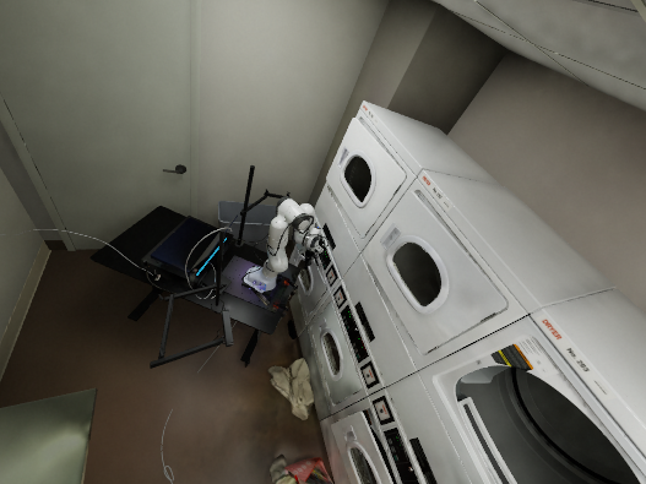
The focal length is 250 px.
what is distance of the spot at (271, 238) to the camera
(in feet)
4.6 feet
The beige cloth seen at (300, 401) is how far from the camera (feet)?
6.7 feet
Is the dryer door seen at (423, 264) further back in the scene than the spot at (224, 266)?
Nope
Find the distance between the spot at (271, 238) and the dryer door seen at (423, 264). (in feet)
2.6 feet
